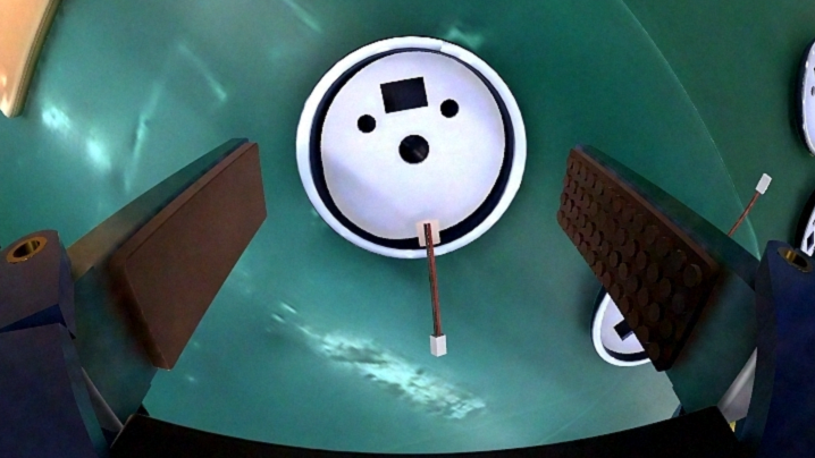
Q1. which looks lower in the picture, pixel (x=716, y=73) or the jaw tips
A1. the jaw tips

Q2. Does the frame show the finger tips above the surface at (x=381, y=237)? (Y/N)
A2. Y

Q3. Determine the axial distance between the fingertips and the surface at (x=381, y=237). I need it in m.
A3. 0.01

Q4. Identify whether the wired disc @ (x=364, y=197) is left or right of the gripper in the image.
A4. left

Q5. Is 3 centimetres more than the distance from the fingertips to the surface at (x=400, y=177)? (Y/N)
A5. Y

